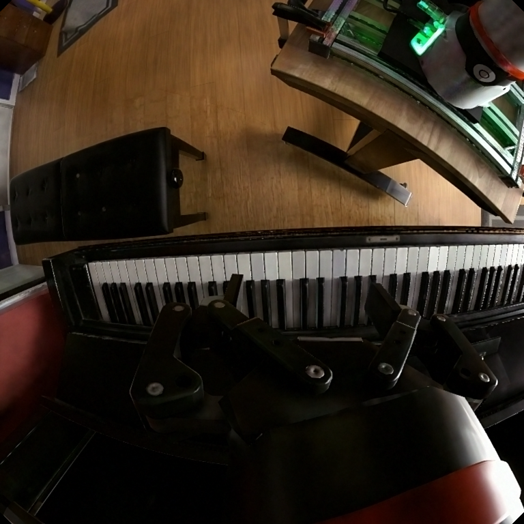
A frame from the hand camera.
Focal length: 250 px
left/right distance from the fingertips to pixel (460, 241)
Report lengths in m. Right 0.370 m
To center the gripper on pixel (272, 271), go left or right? Left
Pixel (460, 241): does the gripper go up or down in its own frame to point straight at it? Down
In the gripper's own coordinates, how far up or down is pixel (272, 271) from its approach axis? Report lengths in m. Down 0.092 m
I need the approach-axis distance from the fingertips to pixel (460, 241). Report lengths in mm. About 231 mm
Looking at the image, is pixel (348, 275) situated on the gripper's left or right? Right
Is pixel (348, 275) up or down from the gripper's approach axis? Down
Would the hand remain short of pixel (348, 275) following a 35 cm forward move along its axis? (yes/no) No
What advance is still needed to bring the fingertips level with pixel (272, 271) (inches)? About 9.4 in
